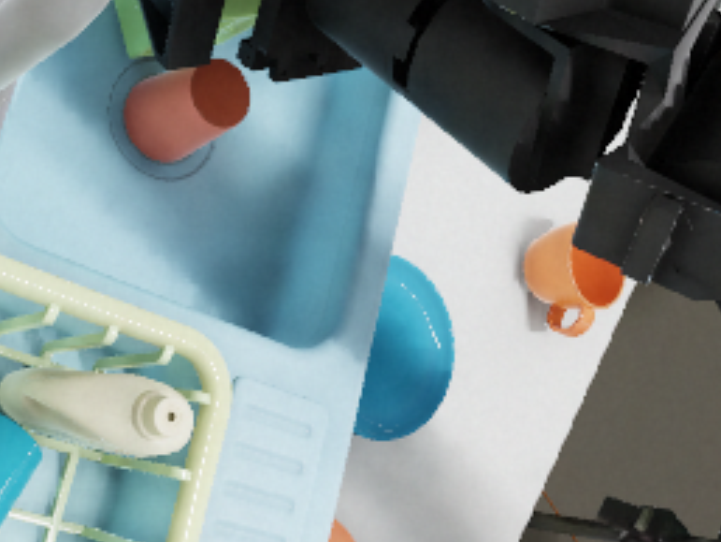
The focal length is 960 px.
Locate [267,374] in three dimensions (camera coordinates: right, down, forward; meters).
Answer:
(-0.039, 0.043, 0.401)

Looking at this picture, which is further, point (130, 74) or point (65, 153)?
point (130, 74)

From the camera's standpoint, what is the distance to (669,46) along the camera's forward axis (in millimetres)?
256

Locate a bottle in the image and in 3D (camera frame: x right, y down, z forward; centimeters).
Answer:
(26, 397), at (-12.5, 4.7, 34.7)

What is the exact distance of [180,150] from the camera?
0.434 metres

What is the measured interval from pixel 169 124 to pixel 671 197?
22.7 centimetres

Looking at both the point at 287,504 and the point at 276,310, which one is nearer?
the point at 287,504

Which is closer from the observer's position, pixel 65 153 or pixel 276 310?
pixel 65 153

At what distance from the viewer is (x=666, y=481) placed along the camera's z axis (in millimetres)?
1886

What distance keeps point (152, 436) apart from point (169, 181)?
157mm

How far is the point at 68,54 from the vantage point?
16.49 inches

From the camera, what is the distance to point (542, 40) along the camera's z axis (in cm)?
27.5

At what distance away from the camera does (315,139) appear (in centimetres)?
49.8

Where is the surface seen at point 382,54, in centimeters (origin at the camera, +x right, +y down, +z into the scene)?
(0.7, -7.2, 32.4)

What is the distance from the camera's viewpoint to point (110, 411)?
329 mm

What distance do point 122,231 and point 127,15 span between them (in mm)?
100

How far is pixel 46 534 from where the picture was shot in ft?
1.261

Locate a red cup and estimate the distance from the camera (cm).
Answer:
(164, 136), 42.5 cm

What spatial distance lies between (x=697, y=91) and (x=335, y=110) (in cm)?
22.6
